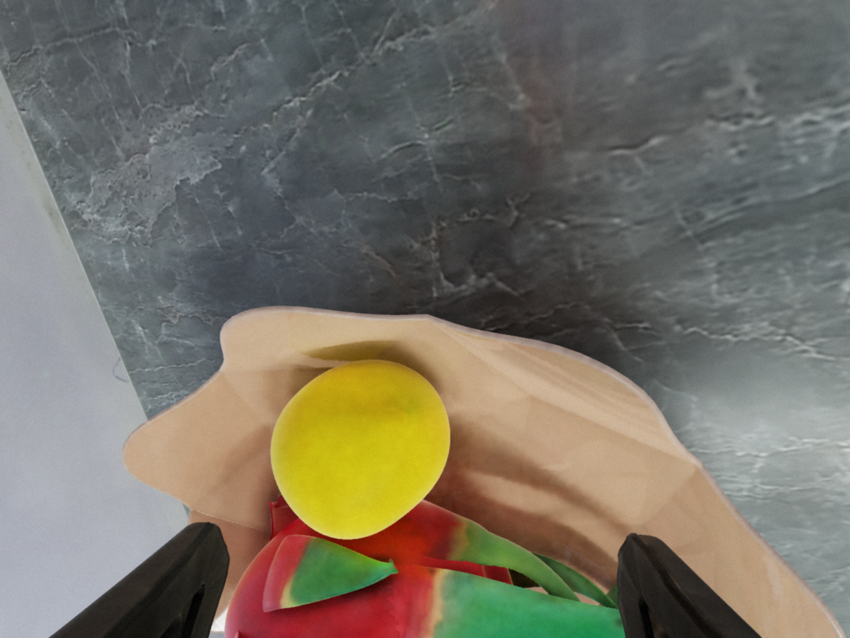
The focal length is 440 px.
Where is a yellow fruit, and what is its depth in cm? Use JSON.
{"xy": [362, 478], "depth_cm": 12.9}
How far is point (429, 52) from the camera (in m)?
0.15
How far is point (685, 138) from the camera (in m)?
0.14
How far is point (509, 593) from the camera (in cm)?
14.8
